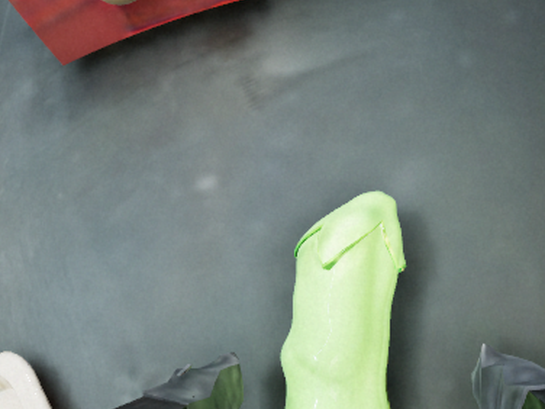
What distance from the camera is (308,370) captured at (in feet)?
0.282

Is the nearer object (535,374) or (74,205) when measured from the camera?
(535,374)

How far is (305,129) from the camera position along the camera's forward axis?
5.70 inches

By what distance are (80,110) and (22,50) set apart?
101 millimetres

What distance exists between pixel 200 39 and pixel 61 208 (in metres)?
0.100

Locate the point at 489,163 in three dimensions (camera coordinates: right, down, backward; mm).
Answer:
(81, -16, -127)

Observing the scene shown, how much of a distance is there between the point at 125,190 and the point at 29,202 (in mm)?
57

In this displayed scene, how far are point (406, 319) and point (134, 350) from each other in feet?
0.312

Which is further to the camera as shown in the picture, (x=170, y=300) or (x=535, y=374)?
(x=170, y=300)

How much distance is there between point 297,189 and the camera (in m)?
0.136

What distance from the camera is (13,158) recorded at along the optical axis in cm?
17.1

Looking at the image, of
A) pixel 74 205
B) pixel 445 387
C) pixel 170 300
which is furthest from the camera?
pixel 74 205

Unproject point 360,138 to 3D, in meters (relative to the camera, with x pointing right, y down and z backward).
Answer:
(0.032, -0.025, -0.139)

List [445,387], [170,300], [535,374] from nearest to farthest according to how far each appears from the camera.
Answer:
[535,374], [445,387], [170,300]

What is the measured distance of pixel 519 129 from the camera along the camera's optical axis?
0.130 m

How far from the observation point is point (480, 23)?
15.3cm

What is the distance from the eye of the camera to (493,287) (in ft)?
0.364

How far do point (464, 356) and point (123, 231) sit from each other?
13.1cm

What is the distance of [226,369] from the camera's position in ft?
0.299

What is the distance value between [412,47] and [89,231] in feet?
0.519

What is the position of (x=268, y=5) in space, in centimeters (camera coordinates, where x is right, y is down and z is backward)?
(-0.5, -10.0, -17.6)

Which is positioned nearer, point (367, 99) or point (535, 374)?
point (535, 374)

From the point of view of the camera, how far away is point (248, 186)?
5.52 inches
